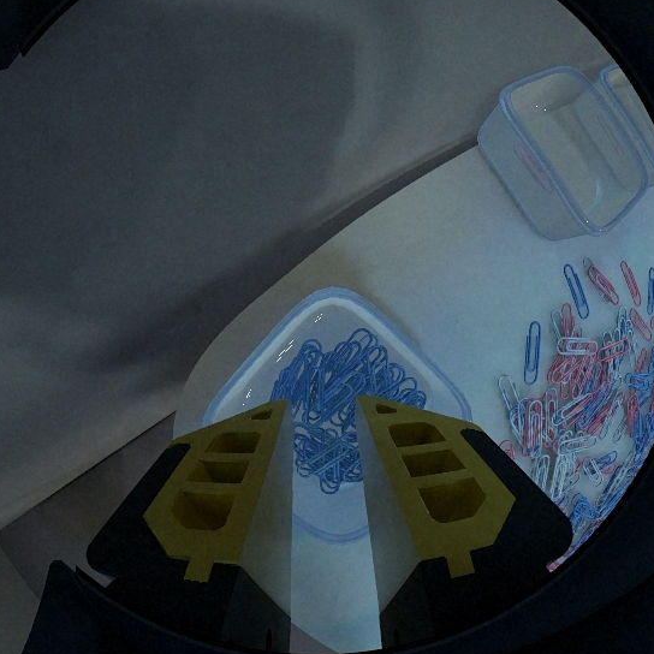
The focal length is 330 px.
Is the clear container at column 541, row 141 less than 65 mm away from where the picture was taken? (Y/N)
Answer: N
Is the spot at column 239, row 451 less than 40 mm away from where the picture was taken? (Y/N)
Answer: N
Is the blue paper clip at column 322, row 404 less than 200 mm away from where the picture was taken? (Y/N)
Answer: Y
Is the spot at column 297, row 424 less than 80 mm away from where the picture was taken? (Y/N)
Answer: N
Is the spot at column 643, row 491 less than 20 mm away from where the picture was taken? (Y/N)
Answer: Y
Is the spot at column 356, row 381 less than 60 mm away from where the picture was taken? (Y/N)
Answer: N
